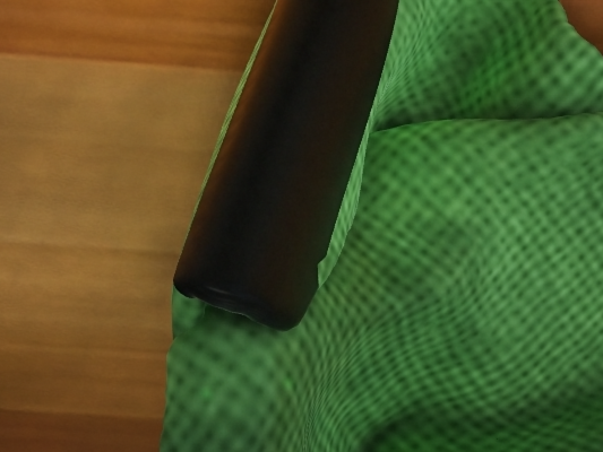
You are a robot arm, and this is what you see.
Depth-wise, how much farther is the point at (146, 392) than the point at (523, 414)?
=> 2.8 cm.
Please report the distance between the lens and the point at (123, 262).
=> 13.4 cm.
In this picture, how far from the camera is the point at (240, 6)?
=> 12.0 cm.
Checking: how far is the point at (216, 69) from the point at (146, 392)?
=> 5.6 cm.
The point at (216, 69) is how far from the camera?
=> 12.3 cm.
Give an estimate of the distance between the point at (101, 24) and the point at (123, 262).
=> 3.7 cm.
